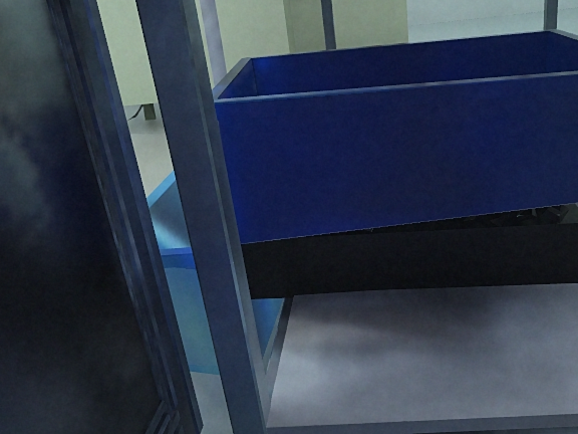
Operator: Is the spot at pixel x=529, y=314 or is the spot at pixel x=518, y=90 the farther one from the camera? Format: JSON
Robot: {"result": "spot at pixel x=529, y=314"}
Operator: Checking: how far is the spot at pixel x=413, y=176 from the blue crate at x=404, y=161? Answer in millimeters. Format: JSON
Robot: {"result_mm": 18}
Operator: how far is it the spot at pixel x=73, y=343 to the spot at pixel x=529, y=314
Answer in millimeters. Format: JSON
Robot: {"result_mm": 457}
Operator: Let me know the depth of the spot at pixel x=73, y=343. Answer in millimeters. Format: JSON
Robot: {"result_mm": 389}
Operator: Which has more distance from the camera: the spot at pixel x=4, y=398 or the blue crate at x=404, y=161? Format: JSON
Robot: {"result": "blue crate at x=404, y=161"}
